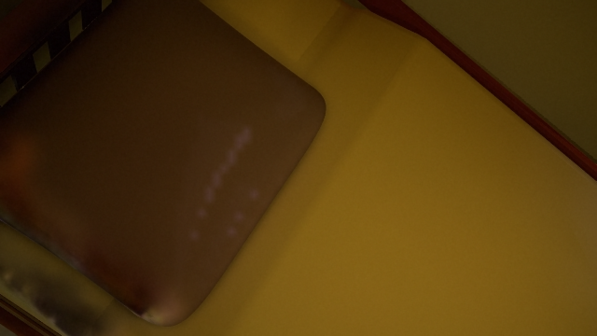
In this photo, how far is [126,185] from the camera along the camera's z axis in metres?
0.905

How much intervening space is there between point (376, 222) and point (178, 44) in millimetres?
528

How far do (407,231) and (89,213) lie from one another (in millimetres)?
619

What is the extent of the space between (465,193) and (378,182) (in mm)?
216

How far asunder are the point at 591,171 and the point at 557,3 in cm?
48.8

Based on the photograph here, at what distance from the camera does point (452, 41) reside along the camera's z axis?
1302mm

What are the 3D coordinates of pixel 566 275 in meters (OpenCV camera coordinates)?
(0.616, 0.247, 1.211)

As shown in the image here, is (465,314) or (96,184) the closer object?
(96,184)

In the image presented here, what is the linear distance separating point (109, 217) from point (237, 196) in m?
0.225

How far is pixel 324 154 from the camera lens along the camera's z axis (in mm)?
1097

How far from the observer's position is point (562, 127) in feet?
4.394

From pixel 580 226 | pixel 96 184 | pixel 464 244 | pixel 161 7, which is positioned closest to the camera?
pixel 96 184

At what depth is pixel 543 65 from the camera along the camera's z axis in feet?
3.998

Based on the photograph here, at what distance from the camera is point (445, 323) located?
1072mm

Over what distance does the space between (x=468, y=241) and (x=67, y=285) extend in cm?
80.9

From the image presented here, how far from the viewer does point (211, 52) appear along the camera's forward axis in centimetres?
103.4

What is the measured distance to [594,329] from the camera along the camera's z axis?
119.8 cm

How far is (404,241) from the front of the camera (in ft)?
3.575

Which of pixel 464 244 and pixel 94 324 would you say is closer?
pixel 94 324

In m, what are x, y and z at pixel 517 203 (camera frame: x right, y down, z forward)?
(0.505, 0.081, 1.217)

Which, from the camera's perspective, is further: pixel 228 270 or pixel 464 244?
pixel 464 244

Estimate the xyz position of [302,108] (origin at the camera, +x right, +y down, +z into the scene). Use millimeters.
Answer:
(9, -123, 1096)

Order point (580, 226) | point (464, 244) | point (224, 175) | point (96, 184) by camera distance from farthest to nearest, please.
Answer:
point (580, 226), point (464, 244), point (224, 175), point (96, 184)
